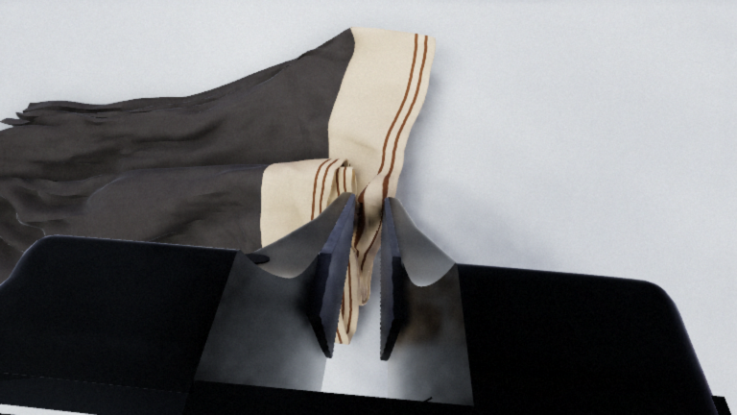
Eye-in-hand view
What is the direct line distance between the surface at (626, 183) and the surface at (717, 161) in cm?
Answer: 4.6 centimetres
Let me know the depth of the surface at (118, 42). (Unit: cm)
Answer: 20.3 centimetres
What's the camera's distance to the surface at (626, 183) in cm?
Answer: 19.1 centimetres
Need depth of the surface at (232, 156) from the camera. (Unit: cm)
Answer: 19.0 centimetres
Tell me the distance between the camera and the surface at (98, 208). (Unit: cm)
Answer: 18.0 centimetres
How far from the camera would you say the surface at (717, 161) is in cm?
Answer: 18.8 centimetres
